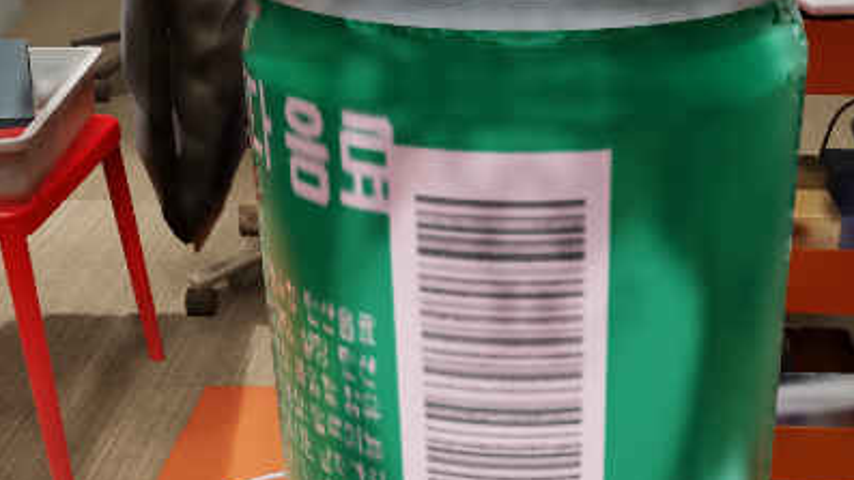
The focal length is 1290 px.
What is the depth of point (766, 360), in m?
0.121
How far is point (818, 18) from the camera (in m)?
1.476
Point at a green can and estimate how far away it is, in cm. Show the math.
Location: (510, 422)
Endpoints: (267, 294), (787, 294)
Size in pixels = 787 - 267 = 520 px
Real size ~ 4.7 cm
Distance from the camera = focal length * real size / size in pixels = 1290 * 4.7 / 520 = 11.7 cm
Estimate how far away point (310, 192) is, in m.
0.107
